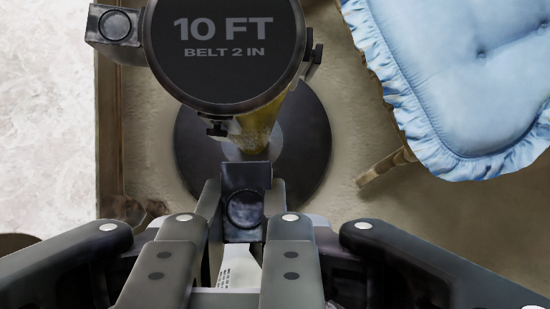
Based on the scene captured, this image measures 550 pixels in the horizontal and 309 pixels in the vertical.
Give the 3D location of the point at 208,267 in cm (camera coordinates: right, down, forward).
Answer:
(-1.7, 3.0, 14.4)

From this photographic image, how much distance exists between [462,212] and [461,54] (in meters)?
0.543

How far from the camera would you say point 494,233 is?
1.238 m

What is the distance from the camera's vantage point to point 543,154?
124.9cm

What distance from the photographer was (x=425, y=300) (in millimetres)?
118

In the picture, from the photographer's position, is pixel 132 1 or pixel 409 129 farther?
pixel 132 1

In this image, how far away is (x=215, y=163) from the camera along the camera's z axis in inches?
46.22

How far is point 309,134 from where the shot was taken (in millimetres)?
1190

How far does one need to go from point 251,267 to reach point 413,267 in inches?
36.59

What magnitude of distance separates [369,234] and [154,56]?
0.391 feet

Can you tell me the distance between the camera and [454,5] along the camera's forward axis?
800 mm

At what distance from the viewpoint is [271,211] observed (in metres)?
0.154

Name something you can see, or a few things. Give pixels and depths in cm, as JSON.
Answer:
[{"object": "barrier pole", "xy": [235, 219], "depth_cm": 17.2}]

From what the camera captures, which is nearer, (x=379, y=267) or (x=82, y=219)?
(x=379, y=267)

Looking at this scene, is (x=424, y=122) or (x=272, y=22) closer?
(x=272, y=22)

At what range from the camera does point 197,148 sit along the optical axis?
3.882 ft

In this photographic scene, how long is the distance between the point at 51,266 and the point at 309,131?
1.080 metres

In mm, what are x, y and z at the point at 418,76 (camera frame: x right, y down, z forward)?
(208, -114, 795)
